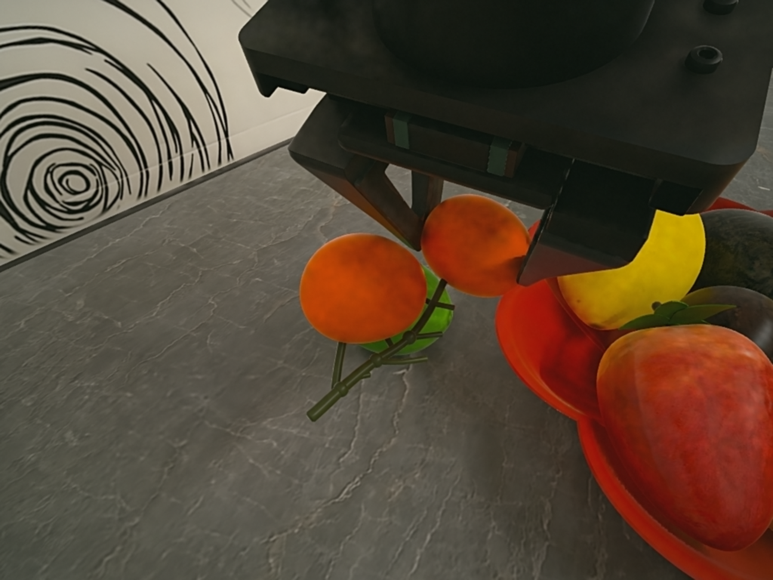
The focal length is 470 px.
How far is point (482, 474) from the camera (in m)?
0.213
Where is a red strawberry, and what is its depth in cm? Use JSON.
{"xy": [685, 464], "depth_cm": 15.1}
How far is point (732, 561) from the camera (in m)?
0.156
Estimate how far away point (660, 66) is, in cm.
8.5
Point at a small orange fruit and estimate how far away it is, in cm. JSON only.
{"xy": [346, 303], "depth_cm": 14.3}
